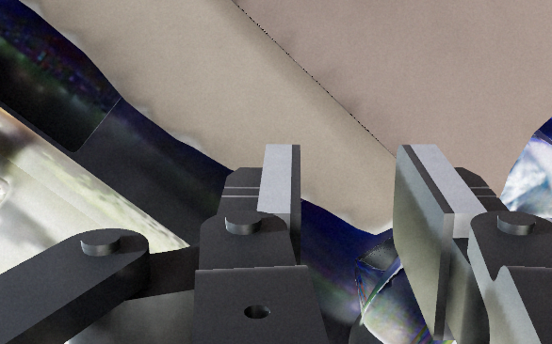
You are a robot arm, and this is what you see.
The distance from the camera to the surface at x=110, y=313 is 3 inches.
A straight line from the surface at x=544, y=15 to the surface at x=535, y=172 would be 18 inches long.
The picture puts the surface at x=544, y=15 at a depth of 12 inches.
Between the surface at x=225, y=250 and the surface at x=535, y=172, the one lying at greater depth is the surface at x=535, y=172.
